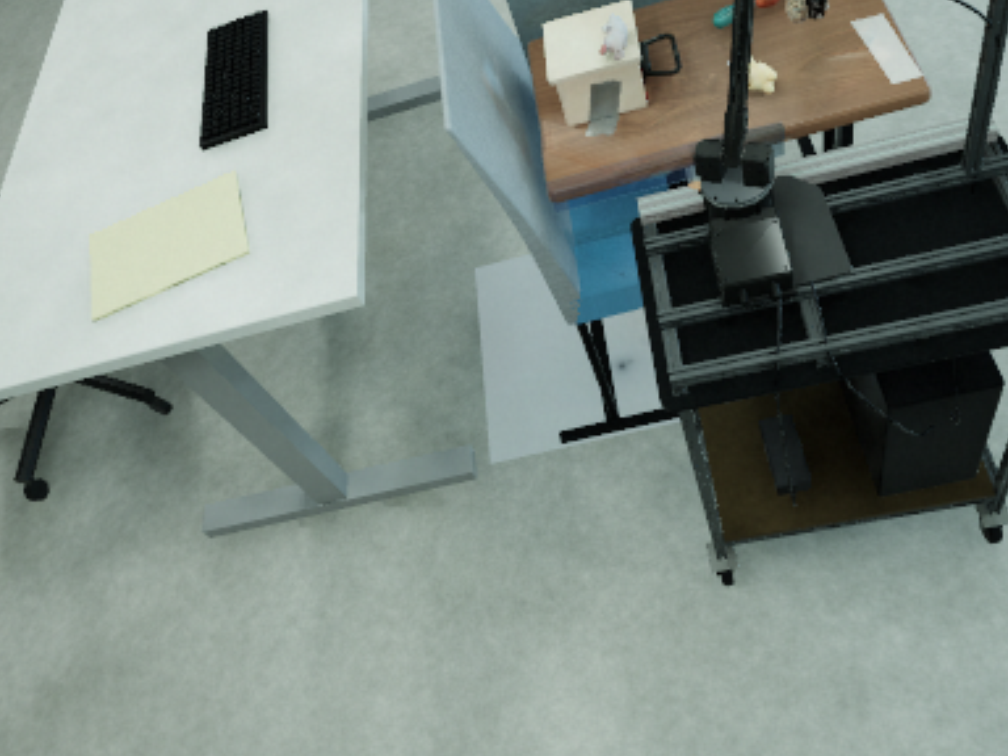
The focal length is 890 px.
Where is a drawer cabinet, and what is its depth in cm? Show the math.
Pixel: (607, 87)
Endpoints: (584, 13), (606, 136)
Span in the image = √((606 - 584)² + (136 - 13)²) = 125 px
Real span ≈ 20.1 cm
Depth = focal length · real span / span in the image = 890 · 20.1 / 125 = 143.1 cm
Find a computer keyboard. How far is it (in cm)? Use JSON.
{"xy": [237, 77], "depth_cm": 167.0}
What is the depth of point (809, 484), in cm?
153.6
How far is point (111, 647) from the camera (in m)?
1.978
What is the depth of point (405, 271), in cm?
234.0
